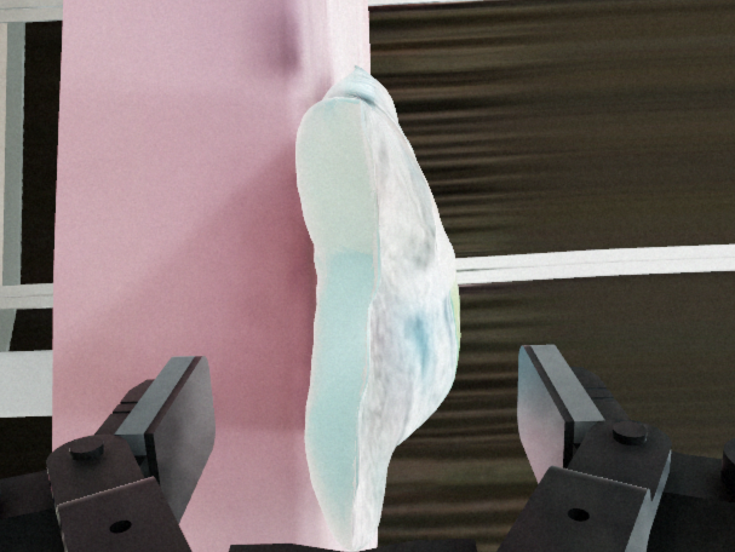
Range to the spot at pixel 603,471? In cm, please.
Its depth is about 9.9cm.
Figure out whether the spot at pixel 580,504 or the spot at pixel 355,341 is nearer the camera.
The spot at pixel 580,504 is nearer the lens.
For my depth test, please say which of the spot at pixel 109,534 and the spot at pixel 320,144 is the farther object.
I'd go with the spot at pixel 320,144.
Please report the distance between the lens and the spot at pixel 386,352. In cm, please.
About 16.2cm from the camera.
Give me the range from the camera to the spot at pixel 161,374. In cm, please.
I'd estimate 14.0cm.
